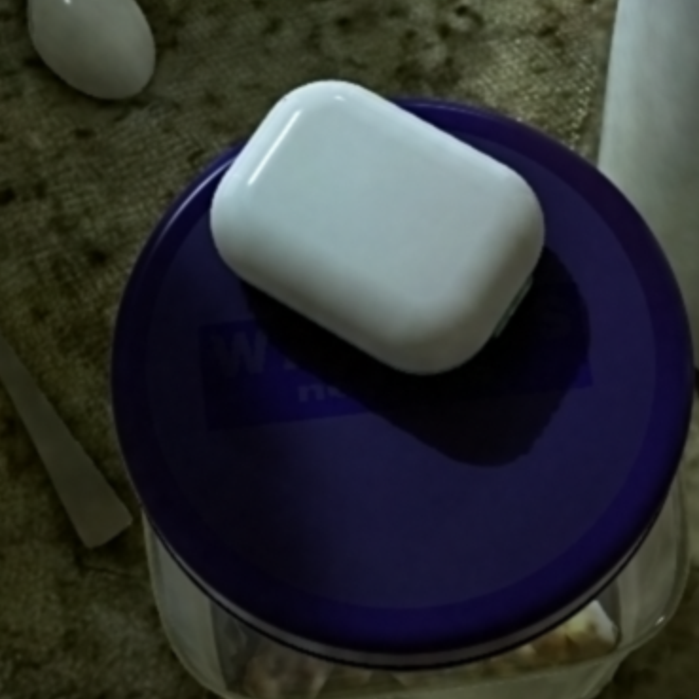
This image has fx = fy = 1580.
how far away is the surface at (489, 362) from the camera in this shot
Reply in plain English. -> That's 12.0 inches.
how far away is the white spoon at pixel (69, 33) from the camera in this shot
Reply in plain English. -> That's 20.4 inches.
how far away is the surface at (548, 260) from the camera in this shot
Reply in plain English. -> That's 12.3 inches.
